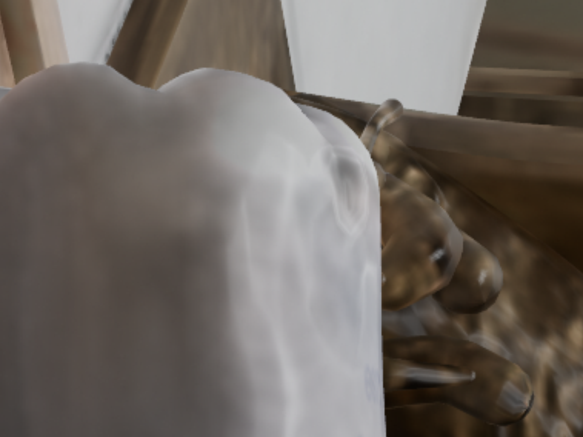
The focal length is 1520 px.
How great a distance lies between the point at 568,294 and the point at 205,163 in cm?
64.0

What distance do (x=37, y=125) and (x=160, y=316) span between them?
25 millimetres

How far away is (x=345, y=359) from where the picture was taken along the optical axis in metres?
0.170

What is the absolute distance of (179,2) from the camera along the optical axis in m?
0.655

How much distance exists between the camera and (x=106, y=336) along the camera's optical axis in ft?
0.512

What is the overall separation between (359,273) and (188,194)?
25 mm

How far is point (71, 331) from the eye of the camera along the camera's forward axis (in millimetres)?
156

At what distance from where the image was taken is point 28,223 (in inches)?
6.27

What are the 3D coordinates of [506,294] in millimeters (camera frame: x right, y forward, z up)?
(104, 763, -37)

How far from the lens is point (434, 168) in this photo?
772 millimetres

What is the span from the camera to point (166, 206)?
160mm

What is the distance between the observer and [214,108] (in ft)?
0.544

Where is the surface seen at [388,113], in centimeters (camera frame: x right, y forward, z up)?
(4.7, 75.5, 5.2)

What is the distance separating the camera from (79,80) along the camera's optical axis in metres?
0.165

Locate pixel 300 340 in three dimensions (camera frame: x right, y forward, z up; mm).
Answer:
(1, 165, -13)
